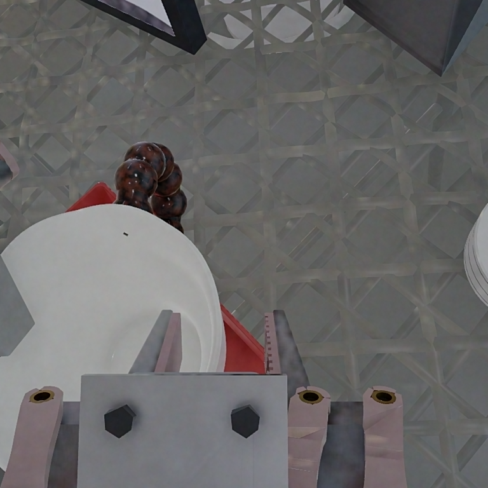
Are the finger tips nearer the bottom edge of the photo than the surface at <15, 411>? No.
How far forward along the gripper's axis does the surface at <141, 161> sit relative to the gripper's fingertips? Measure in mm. About 55 millimetres.
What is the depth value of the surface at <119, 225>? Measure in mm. About 229 millimetres.
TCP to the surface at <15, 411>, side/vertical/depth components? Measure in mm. 87 millimetres left, 40 millimetres down and 11 millimetres forward.
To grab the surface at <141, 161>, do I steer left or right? Left.
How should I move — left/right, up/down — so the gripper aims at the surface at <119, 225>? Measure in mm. 45 millimetres left and 32 millimetres up.
